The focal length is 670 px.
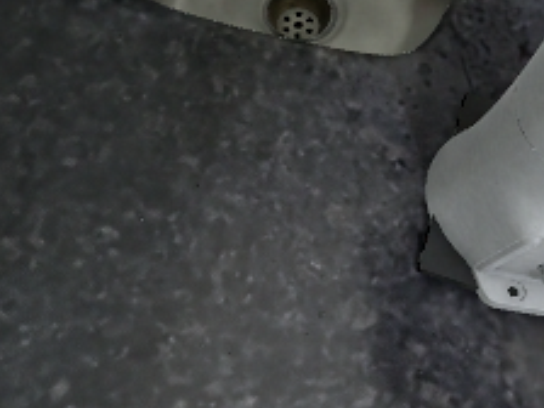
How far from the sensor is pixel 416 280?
1.801ft

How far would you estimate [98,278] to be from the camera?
528mm

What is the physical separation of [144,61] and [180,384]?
294 mm

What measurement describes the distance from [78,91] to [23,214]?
0.128 metres

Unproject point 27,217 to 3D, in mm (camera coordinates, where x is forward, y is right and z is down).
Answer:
(543, -206, 11)

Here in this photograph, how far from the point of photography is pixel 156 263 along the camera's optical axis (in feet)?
1.762

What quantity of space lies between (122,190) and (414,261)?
24.6cm

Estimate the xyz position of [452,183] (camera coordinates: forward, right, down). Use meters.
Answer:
(0.535, 0.136, -0.016)

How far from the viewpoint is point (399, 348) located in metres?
0.527

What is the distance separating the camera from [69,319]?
0.514m

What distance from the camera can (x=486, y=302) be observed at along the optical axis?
0.538 m

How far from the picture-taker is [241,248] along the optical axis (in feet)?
1.797

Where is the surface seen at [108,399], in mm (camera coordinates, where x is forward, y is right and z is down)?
(493, -123, 147)

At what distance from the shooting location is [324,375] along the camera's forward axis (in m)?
0.514

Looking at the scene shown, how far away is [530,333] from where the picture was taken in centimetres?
54.0
